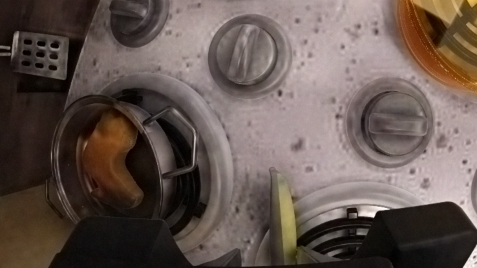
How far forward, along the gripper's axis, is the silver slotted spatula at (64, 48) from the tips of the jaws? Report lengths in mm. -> Around 73 mm to go.
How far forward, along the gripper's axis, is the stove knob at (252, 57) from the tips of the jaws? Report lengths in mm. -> Around 62 mm to go.
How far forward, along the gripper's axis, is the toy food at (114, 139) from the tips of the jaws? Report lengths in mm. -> Around 36 mm to go.
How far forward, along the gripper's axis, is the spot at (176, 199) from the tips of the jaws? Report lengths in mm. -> Around 34 mm to go.
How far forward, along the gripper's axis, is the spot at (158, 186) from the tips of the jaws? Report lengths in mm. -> Around 13 mm to go.
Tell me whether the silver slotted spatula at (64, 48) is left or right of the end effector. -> Left, judging by the image.
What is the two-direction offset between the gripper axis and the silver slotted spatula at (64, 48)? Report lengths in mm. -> It's 141 mm left and 106 mm up.
